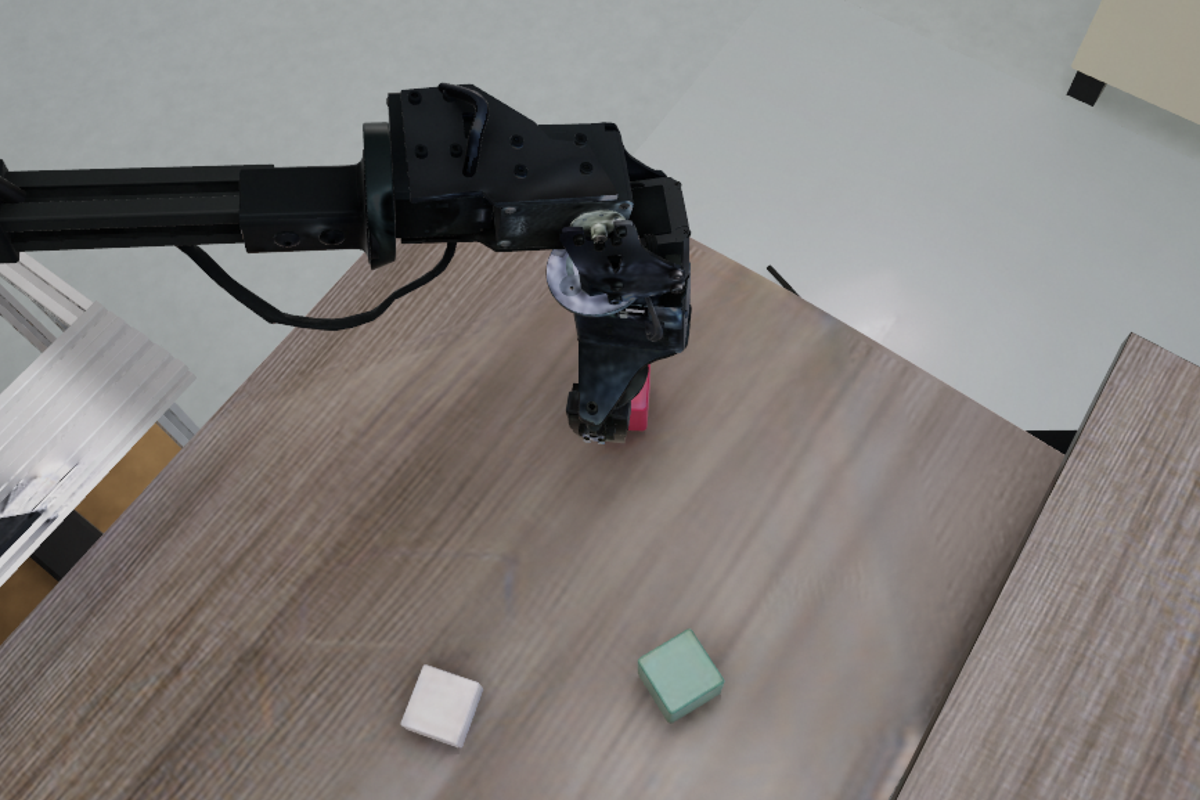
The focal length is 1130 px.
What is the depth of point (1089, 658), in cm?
42.4
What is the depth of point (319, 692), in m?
0.56
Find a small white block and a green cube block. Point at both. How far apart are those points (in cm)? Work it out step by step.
Small white block: at (447, 721), depth: about 53.8 cm
Green cube block: at (692, 678), depth: about 52.7 cm
Difference across the image: about 11.8 cm
Depth difference = 53.8 - 52.7 = 1.1 cm
Distance = sqrt(difference across the image^2 + depth difference^2) = sqrt(11.8^2 + 1.1^2) = 11.9 cm
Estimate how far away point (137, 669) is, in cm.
57.5
